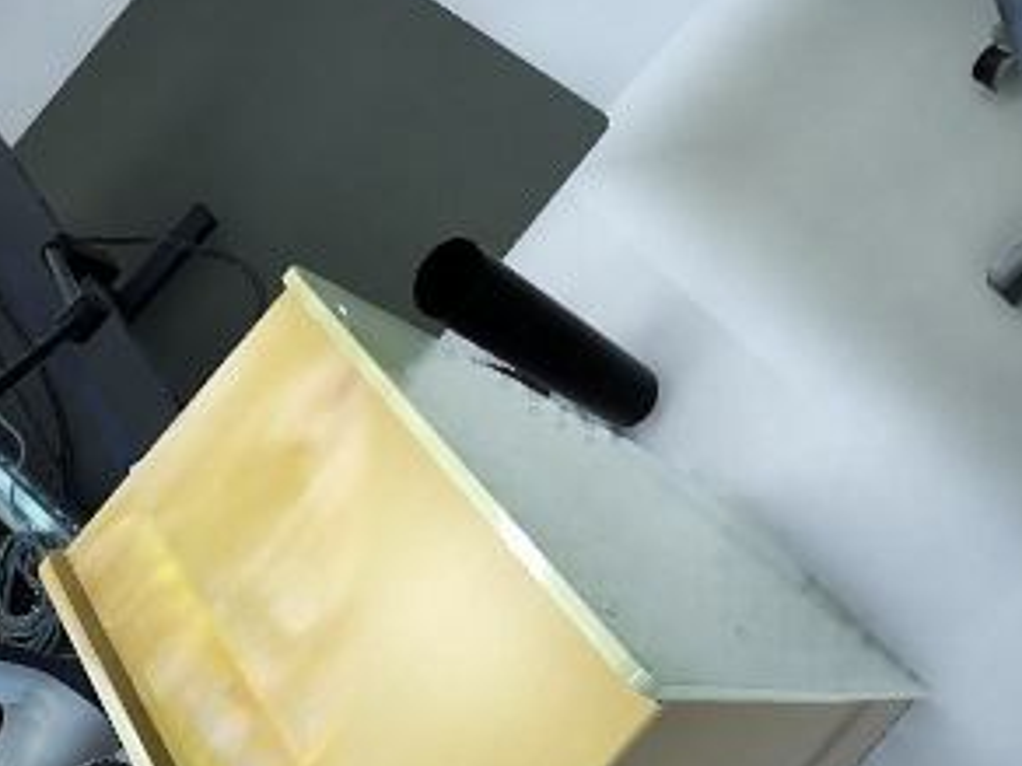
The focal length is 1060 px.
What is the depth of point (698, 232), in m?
1.76
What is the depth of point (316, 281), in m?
0.76
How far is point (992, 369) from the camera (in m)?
1.49
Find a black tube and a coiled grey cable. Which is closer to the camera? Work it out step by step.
Black tube: at (628, 393), depth ≈ 161.4 cm
Coiled grey cable: at (5, 620), depth ≈ 112.4 cm
Compare the depths: 112.4 < 161.4
Closer to the camera: coiled grey cable
